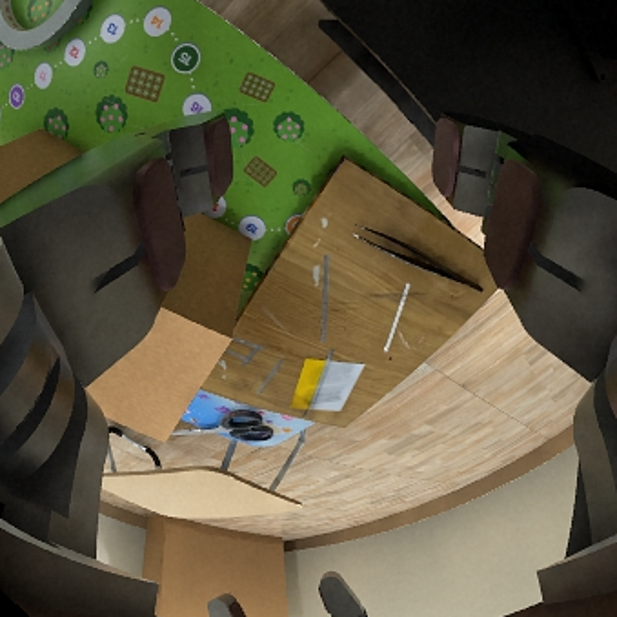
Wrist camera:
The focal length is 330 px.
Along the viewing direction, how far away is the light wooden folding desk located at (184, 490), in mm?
735
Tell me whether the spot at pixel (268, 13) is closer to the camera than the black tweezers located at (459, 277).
nope
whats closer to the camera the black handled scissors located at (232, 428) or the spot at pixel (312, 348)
spot at pixel (312, 348)
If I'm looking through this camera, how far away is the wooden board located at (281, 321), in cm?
28.3
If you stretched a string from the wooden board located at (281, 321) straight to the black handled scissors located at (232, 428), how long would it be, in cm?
21.6
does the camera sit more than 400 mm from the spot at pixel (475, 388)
yep
